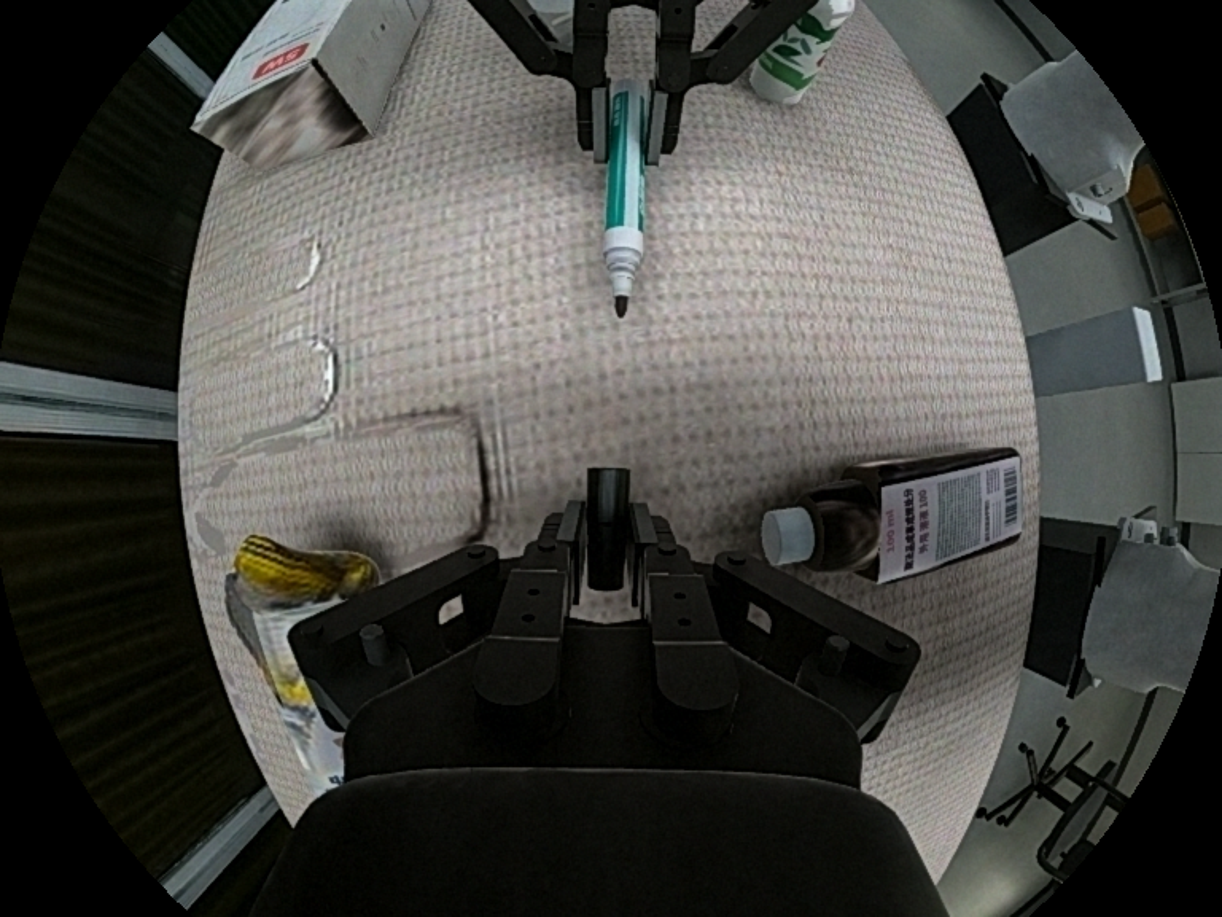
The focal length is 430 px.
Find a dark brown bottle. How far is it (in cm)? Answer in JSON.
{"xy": [907, 524], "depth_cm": 15.3}
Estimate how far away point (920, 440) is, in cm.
19.6
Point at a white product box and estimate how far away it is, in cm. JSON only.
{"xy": [314, 77], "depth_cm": 12.0}
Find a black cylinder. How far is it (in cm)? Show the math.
Location: (602, 545)
Edges: (603, 591), (609, 468)
Apparent size = sqrt((609 - 603)^2 + (591 - 468)^2) = 123 px
Real size: about 4.4 cm
Distance from the camera = focal length * real size / apparent size = 430 * 4.4 / 123 = 15.4 cm
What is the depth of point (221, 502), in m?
0.19
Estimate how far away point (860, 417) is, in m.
0.20
